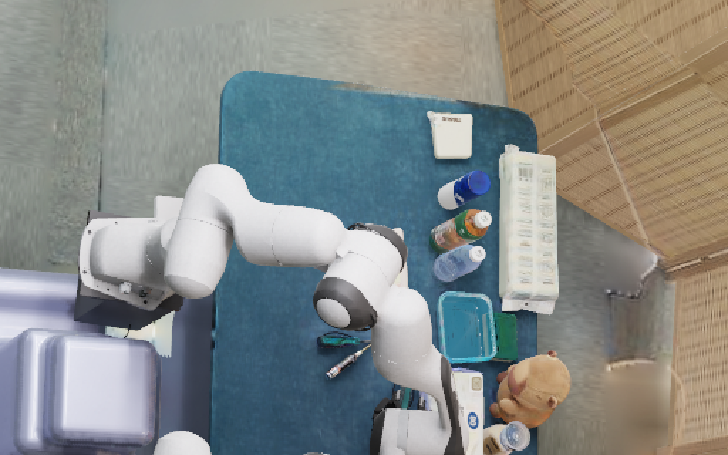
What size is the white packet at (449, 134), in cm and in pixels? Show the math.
Physical span ~ 9.7 cm
Edge pixels: (449, 113), (449, 158)
Span in the image = 158 - 113 = 45 px
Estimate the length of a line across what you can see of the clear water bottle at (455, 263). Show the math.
Physical span ~ 5.5 cm
Edge pixels: (450, 251), (461, 275)
Span in the image = sqrt((461 - 450)**2 + (275 - 251)**2) = 26 px
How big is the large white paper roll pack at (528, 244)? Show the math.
Physical span ~ 33.4 cm
Edge pixels: (528, 152), (528, 311)
Span in the image = 311 - 152 = 159 px
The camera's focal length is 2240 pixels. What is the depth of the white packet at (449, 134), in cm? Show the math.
Distance from the camera = focal length * physical span / span in the image = 2240 * 9.7 / 45 = 482.8 cm
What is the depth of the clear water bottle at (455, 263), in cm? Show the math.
Distance from the camera = focal length * physical span / span in the image = 2240 * 5.5 / 26 = 473.8 cm
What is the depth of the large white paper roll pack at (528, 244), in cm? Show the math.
Distance from the camera = focal length * physical span / span in the image = 2240 * 33.4 / 159 = 470.5 cm
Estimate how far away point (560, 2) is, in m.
5.28
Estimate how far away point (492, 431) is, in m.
4.51
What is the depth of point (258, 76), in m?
4.58
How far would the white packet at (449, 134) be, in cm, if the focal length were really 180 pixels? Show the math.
Distance from the camera = focal length * physical span / span in the image = 180 * 9.7 / 45 = 38.8 cm
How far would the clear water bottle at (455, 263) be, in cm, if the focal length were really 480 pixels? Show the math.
Distance from the camera = focal length * physical span / span in the image = 480 * 5.5 / 26 = 101.5 cm
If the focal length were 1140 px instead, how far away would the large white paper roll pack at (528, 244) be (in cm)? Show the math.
Distance from the camera = focal length * physical span / span in the image = 1140 * 33.4 / 159 = 239.5 cm
